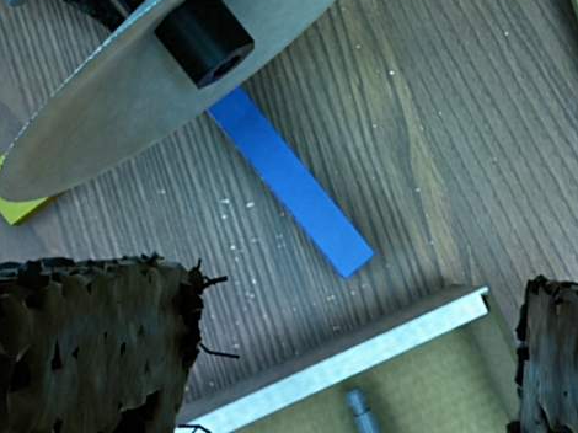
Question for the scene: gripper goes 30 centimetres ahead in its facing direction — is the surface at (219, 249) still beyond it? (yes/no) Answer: no
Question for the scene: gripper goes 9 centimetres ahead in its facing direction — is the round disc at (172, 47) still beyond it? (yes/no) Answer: yes
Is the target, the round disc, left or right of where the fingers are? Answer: left
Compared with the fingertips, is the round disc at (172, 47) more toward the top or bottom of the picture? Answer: top
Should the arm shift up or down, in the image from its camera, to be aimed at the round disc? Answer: up
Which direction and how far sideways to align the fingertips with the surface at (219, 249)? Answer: left by 6.5 centimetres
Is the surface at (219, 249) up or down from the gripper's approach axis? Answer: down
